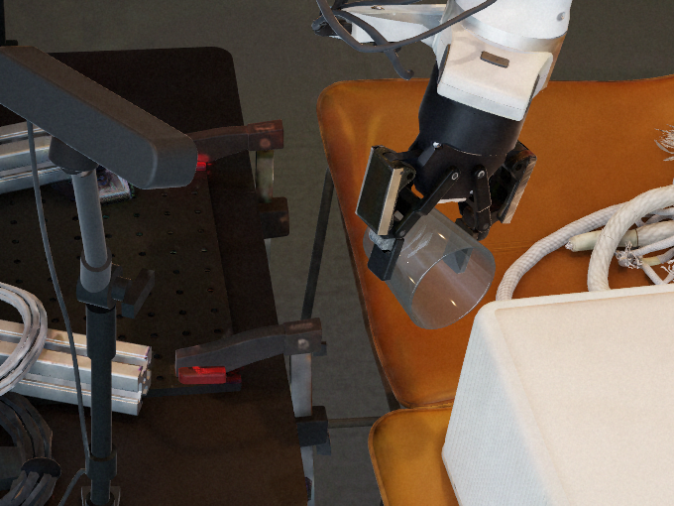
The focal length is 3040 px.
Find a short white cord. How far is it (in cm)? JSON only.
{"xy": [663, 258], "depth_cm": 272.8}
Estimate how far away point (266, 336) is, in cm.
237.3
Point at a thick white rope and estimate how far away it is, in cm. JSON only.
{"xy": [617, 233], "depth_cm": 270.3}
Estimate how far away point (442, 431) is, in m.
2.484
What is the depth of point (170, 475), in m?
2.307
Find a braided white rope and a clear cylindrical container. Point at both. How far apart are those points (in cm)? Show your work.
Braided white rope: pixel (505, 288), depth ≈ 265.6 cm
Clear cylindrical container: pixel (455, 279), depth ≈ 227.2 cm
Offset across the image ≈ 4.1 cm
Depth offset = 265.6 - 227.2 = 38.4 cm
Straight-line distance = √(offset across the image² + depth offset²) = √(4.1² + 38.4²) = 38.6 cm
